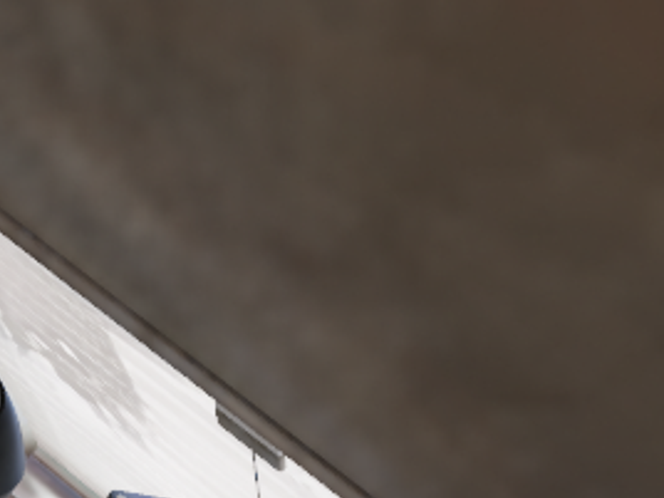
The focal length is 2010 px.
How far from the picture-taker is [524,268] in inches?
25.20

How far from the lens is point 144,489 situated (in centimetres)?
144.1

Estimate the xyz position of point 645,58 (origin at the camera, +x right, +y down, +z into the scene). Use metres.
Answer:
(0.078, -0.047, 0.506)

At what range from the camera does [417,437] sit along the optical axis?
82.3 centimetres

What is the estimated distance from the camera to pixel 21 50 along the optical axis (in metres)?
0.82

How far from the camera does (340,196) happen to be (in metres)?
0.70

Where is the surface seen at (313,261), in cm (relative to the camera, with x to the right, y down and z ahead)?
(-0.7, 0.5, 76.2)

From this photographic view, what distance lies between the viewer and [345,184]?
69.0cm

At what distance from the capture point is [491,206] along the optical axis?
624 millimetres

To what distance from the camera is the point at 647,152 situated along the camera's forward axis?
537 millimetres

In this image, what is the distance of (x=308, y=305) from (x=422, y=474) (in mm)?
102

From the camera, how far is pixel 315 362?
84.4 centimetres

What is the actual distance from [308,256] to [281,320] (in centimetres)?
8.0

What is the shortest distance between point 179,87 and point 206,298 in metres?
0.17

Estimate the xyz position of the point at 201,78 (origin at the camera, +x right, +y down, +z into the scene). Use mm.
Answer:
(-46, -60, 710)
